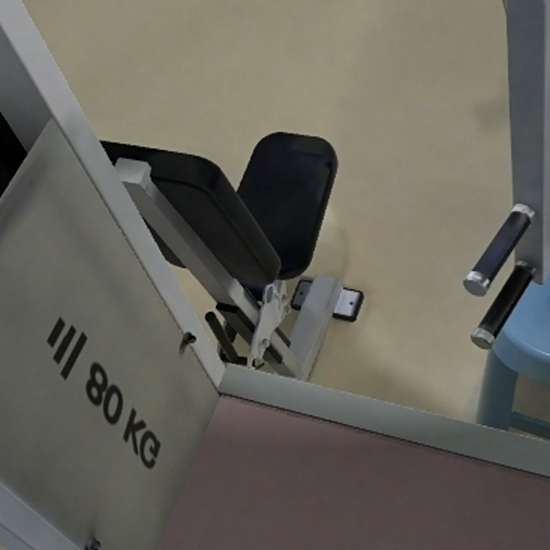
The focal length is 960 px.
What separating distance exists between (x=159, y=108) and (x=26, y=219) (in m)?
2.10

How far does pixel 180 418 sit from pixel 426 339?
3.147ft

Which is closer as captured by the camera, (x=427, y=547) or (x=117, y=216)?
(x=427, y=547)

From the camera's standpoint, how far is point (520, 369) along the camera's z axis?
2132 mm

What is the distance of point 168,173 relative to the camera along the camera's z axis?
5.359 feet

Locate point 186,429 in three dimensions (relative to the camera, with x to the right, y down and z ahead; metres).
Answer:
(-0.177, 0.307, 1.941)

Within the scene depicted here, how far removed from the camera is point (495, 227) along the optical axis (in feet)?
9.16

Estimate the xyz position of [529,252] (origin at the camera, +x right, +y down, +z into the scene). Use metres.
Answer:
(0.385, -0.035, 1.445)

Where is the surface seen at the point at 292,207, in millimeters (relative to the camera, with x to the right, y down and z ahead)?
(42, -160, 2259)

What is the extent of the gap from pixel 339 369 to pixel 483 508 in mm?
2077

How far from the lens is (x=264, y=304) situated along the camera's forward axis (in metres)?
2.21

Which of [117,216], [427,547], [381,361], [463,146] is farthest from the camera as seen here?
[463,146]

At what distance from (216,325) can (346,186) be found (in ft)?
3.47

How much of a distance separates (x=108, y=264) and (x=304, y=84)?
187.8 centimetres

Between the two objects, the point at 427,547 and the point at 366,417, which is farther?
the point at 366,417

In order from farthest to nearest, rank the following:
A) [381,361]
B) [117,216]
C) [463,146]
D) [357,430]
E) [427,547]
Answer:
[463,146]
[381,361]
[117,216]
[357,430]
[427,547]

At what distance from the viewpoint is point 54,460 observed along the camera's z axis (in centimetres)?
151.5

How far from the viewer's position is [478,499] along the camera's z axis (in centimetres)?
58.5

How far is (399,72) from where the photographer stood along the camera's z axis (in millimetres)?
3205

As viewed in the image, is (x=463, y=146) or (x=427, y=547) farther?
(x=463, y=146)

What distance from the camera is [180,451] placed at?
6.353ft

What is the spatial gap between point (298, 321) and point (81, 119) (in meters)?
1.38

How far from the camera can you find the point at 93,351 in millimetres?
1555
